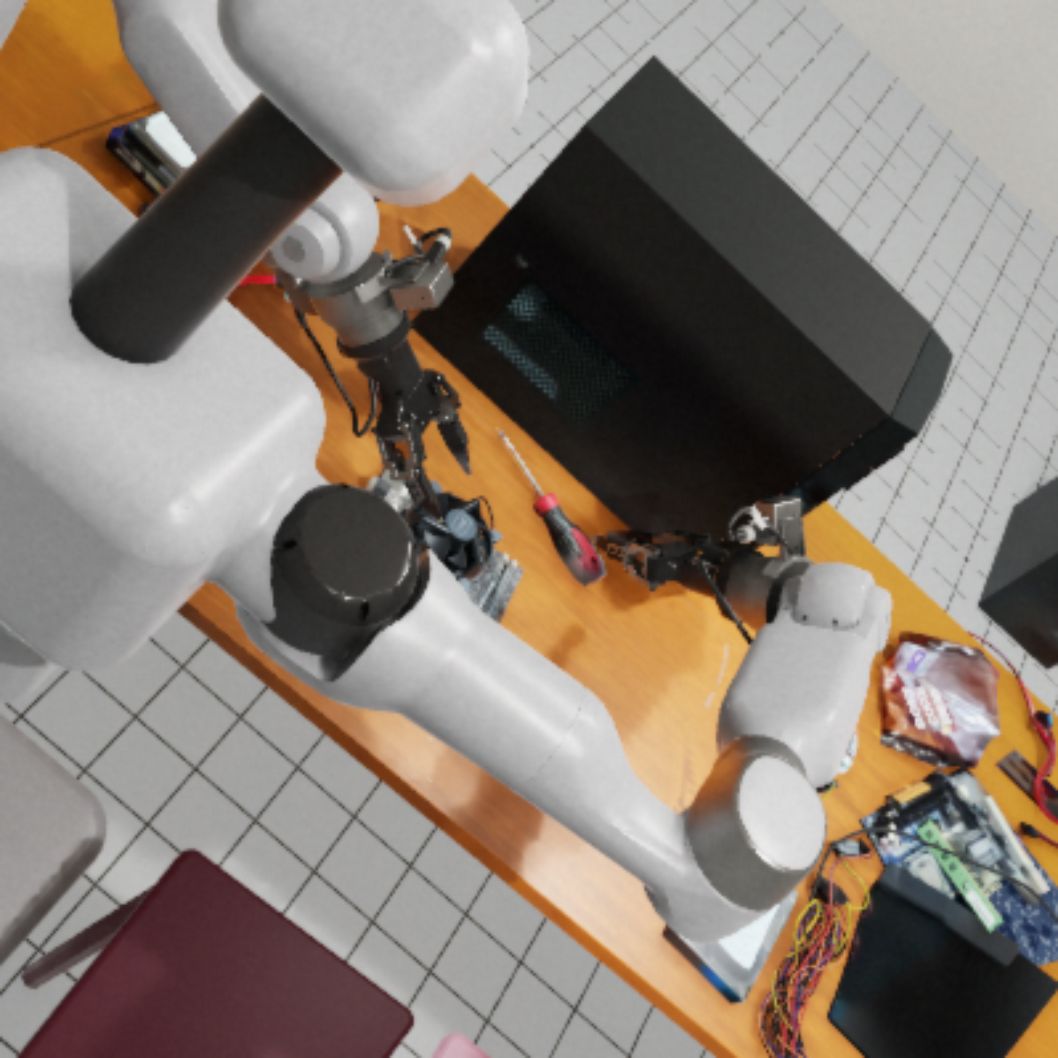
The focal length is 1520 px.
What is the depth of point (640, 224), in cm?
147.5
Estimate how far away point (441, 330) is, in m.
1.653
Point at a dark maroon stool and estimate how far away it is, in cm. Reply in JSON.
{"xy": [202, 1048], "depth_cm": 142.3}
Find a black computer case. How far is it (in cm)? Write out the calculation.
Position in the image: (714, 391)
Edge pixels: (530, 188), (842, 490)
Span in the image = √((842 − 530)² + (490 − 188)²) = 434 px
Actual span ≈ 44.0 cm
Distance from the camera = focal length × actual span / span in the image = 1520 × 44.0 / 434 = 154.1 cm
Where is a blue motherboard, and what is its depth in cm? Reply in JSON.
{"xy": [945, 799], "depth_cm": 177.0}
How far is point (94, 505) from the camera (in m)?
0.911
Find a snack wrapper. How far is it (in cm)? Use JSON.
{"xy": [926, 714], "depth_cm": 178.1}
